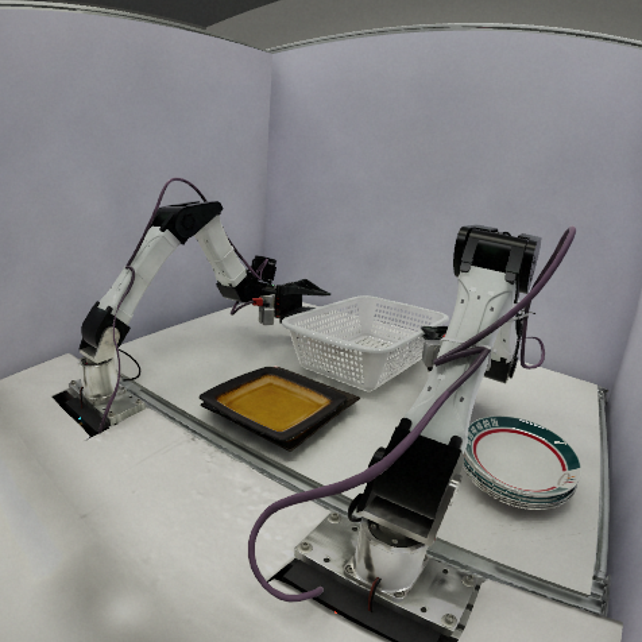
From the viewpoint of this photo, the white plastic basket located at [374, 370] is 74.5 cm away.
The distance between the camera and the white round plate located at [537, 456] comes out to 55.2 cm.
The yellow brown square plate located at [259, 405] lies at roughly 68.9 cm from the camera.
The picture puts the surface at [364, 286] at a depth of 123.4 cm.
